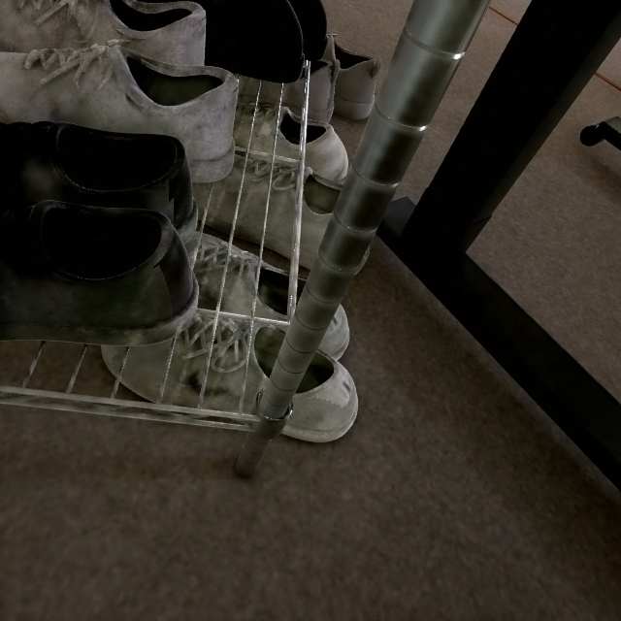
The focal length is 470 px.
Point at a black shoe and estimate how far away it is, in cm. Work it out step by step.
Location: (126, 255)
Endpoints: (99, 206), (99, 345)
Apparent span = 345 - 206 = 139 px
True span ~ 10.3 cm
Depth = focal length * true span / apparent span = 470 * 10.3 / 139 = 34.8 cm
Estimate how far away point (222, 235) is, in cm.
66.0
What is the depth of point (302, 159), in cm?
55.7
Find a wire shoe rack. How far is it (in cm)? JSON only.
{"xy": [385, 137], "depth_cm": 16.4}
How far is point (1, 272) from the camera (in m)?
0.296
